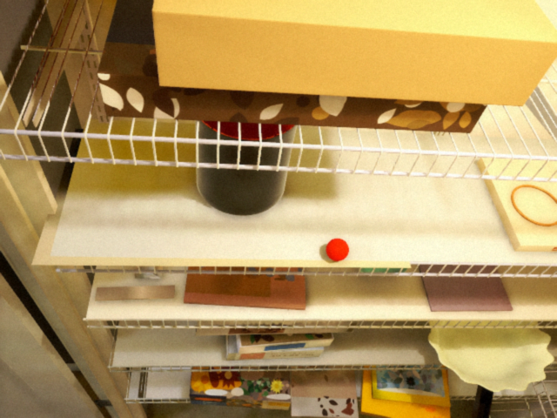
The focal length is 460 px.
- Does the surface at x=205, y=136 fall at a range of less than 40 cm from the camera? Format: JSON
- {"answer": false}
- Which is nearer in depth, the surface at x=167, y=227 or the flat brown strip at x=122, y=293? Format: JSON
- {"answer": "surface at x=167, y=227"}
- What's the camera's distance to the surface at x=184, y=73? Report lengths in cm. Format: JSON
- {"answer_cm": 49.2}
